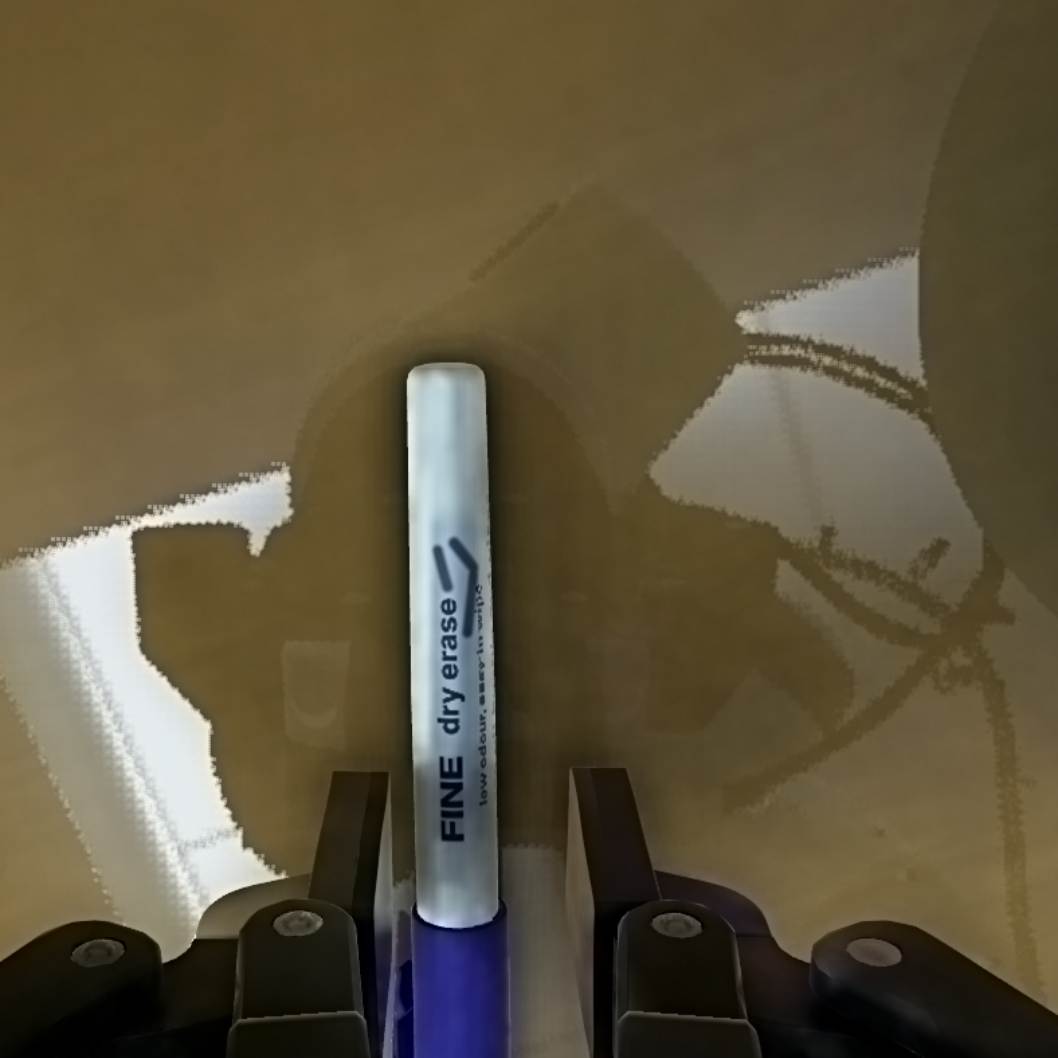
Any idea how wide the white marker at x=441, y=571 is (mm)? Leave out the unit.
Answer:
10
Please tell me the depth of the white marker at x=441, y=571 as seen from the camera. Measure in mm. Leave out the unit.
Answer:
176
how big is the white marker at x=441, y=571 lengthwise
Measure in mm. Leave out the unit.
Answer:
74
